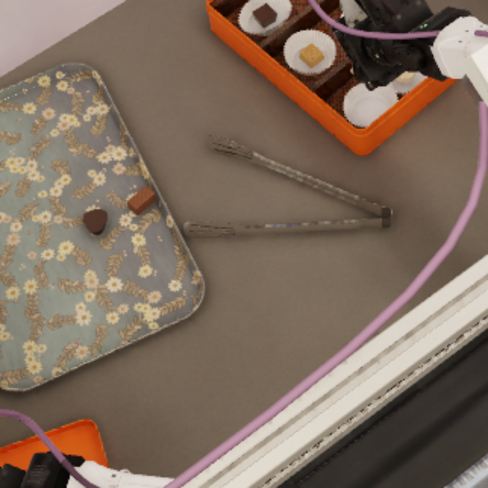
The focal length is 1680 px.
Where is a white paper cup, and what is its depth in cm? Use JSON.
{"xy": [293, 56], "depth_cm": 234.1}
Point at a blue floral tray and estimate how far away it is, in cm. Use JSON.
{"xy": [70, 143], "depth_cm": 229.1}
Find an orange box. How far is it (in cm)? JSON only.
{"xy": [359, 140], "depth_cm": 222.2}
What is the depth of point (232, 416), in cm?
204.3
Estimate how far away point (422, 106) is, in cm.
228.4
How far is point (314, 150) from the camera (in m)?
2.262
